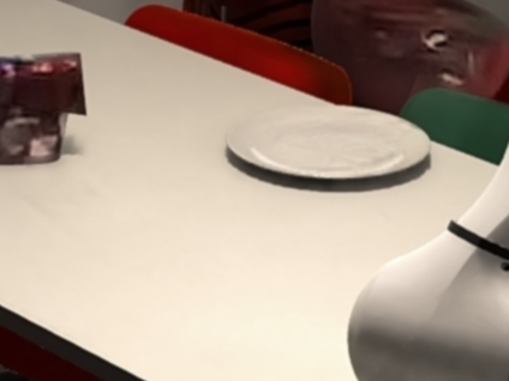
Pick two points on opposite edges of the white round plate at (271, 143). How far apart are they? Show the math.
Real size ≈ 26.3 cm
Opposite edges: (225, 141), (430, 141)
Size in the image = 430 - 225 = 205 px
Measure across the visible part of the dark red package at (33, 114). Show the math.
Real size ≈ 13.9 cm
Opposite edges: (31, 54), (36, 163)
Size in the image = sqrt((36 - 31)^2 + (163 - 54)^2) = 109 px
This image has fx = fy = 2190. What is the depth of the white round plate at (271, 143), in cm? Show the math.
Distance from the camera = focal length * real size / size in the image = 2190 * 26.3 / 205 = 281.0 cm
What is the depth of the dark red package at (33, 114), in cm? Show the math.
Distance from the camera = focal length * real size / size in the image = 2190 * 13.9 / 109 = 279.3 cm
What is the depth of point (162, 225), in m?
2.57
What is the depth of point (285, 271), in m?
2.47
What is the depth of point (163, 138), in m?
2.84
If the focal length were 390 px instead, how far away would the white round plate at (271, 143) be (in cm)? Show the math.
Distance from the camera = focal length * real size / size in the image = 390 * 26.3 / 205 = 50.0 cm
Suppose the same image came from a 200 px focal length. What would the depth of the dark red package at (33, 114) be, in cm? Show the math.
Distance from the camera = focal length * real size / size in the image = 200 * 13.9 / 109 = 25.5 cm
